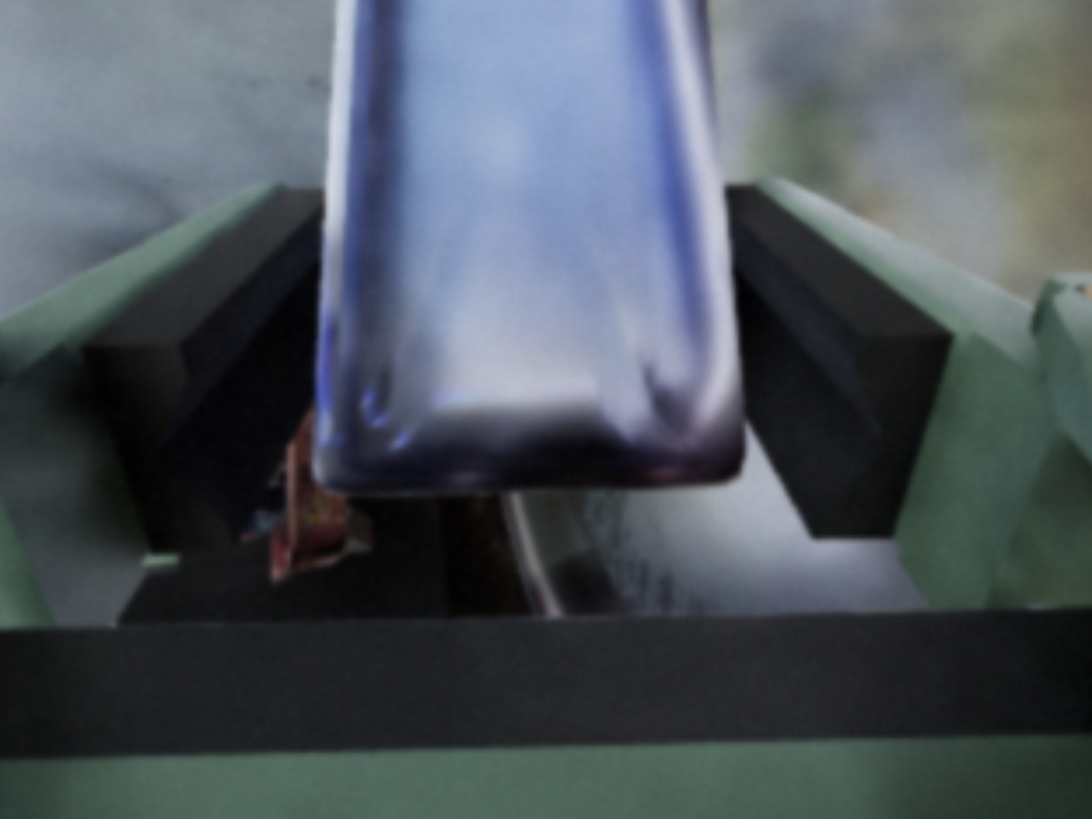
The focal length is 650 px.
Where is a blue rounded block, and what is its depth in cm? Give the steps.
Location: (505, 190)
Endpoints: (332, 94), (713, 86)
Span in pixels = √((713 - 332)² + (94 - 86)²) = 381 px
Actual span ≈ 5.0 cm
Distance from the camera = focal length × actual span / span in pixels = 650 × 5.0 / 381 = 8.5 cm
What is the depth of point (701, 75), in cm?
8.6
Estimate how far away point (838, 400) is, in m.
0.063
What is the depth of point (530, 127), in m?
0.093
